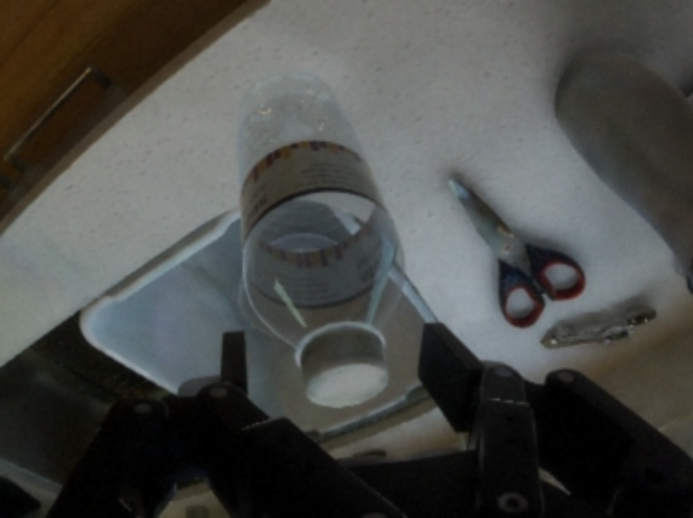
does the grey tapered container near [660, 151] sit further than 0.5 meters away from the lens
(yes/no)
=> No
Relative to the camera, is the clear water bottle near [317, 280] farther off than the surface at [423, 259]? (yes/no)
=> No
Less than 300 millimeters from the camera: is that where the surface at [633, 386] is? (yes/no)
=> No
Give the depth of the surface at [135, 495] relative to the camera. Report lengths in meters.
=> 0.086 meters
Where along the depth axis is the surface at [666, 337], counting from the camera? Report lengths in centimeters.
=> 60.3 centimeters
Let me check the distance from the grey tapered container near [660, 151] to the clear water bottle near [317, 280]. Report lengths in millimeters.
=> 214 millimeters
